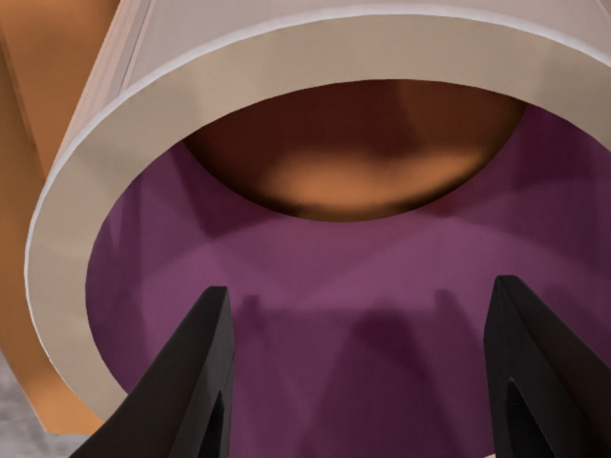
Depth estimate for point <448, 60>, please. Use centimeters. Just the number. 8.5
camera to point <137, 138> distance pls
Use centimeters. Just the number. 9.1
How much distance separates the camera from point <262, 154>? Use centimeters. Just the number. 18.7
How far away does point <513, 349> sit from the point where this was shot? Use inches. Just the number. 3.8
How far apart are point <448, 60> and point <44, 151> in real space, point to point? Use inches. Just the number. 5.1
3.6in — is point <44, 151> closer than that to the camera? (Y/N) N
